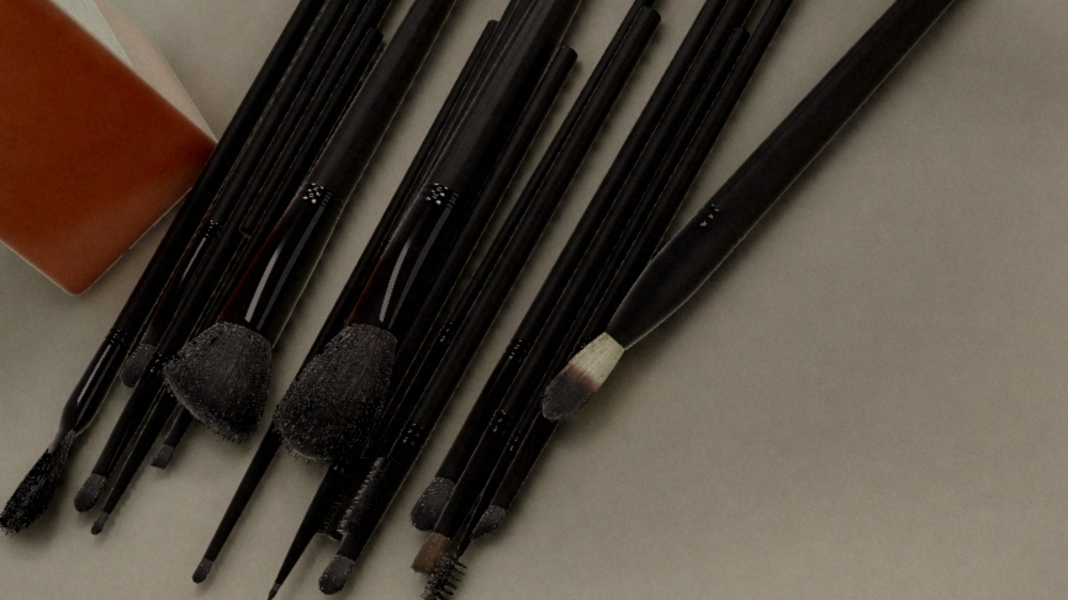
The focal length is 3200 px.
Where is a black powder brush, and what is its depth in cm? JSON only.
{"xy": [334, 377], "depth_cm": 84.3}
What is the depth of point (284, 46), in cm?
97.0
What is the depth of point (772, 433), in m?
0.762
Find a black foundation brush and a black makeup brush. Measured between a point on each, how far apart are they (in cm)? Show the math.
Black foundation brush: pixel (696, 237), depth ≈ 79.7 cm
Black makeup brush: pixel (447, 279), depth ≈ 86.0 cm
Gap across the image ≈ 6.7 cm
Depth gap = 86.0 - 79.7 = 6.3 cm
Total distance = √(gap across the image² + depth gap²) = √(6.7² + 6.3²) = 9.2 cm
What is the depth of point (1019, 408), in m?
0.719
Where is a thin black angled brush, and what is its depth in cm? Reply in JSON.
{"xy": [718, 113], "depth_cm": 83.1}
